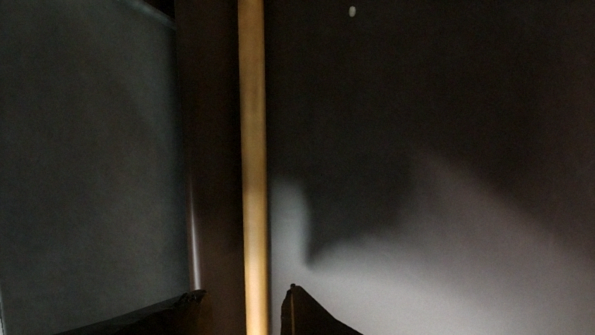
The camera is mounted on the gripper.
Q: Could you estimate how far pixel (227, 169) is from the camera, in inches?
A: around 3.6in
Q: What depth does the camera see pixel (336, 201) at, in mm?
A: around 86mm
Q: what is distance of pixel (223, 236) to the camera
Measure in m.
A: around 0.092m
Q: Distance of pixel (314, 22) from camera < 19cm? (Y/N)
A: Y
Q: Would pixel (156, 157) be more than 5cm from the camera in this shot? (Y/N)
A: Y
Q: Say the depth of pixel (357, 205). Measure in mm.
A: around 84mm
